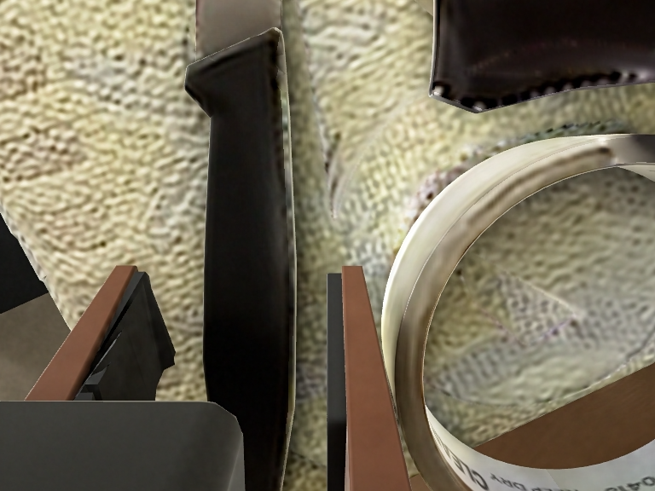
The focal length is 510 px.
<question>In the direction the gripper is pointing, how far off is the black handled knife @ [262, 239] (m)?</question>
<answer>0.012</answer>
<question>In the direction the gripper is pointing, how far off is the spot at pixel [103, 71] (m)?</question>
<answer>0.038</answer>
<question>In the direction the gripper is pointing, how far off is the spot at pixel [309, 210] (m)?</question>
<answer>0.025</answer>
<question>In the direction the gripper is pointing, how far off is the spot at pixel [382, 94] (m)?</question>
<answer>0.036</answer>
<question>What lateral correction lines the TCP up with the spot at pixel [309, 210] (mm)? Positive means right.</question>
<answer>14</answer>
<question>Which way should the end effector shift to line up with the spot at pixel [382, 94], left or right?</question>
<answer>right</answer>
